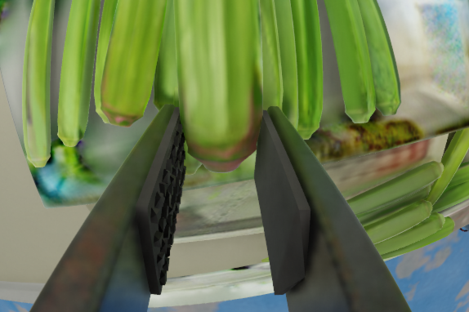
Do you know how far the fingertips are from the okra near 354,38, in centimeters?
10 cm.

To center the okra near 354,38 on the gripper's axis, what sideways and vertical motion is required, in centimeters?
7 cm right, 3 cm up.

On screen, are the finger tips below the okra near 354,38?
Yes.

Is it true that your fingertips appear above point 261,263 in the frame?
Yes.

